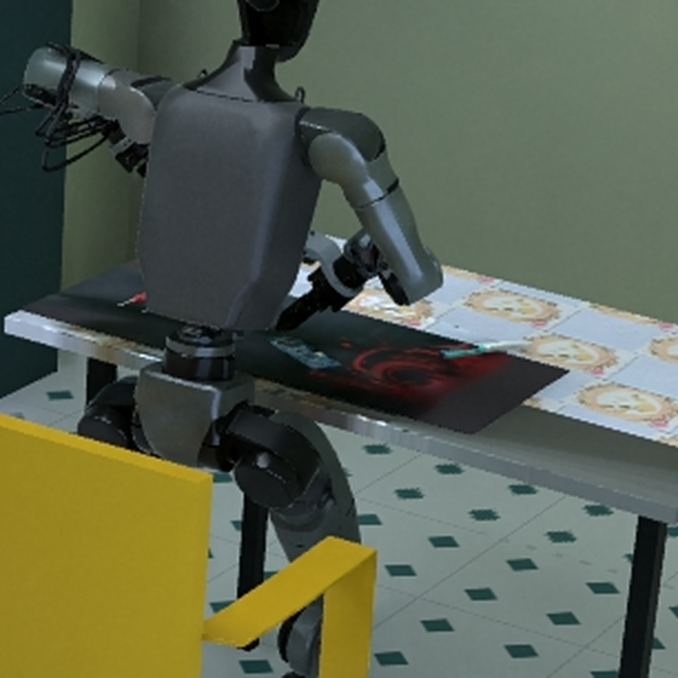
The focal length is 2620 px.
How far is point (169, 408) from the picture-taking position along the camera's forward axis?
3275 mm

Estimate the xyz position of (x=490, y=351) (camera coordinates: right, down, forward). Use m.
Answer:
(0.209, 0.017, 3.599)

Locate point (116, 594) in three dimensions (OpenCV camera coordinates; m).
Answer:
(-0.244, 0.281, 2.887)

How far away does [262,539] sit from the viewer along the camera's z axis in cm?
418.0

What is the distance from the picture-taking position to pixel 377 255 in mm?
3324

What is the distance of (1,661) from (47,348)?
2.31 meters

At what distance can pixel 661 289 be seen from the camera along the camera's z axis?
202.38 inches

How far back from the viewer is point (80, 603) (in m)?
2.92

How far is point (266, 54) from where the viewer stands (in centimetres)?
323.7

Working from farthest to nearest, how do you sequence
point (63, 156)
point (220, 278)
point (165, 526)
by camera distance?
point (63, 156), point (220, 278), point (165, 526)

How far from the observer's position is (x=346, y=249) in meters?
3.44

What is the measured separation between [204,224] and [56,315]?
461 mm

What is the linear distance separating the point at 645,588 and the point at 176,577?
729mm

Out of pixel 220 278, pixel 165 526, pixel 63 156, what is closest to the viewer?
pixel 165 526

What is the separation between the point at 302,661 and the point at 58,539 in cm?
63.0

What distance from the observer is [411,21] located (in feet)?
17.39

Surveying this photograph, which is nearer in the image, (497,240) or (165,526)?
(165,526)

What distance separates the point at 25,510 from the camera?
2915mm

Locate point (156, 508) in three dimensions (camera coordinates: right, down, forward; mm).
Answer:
(-196, 182, 2828)

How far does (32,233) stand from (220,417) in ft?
6.34

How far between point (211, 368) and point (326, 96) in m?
2.26

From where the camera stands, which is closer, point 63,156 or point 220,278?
point 220,278
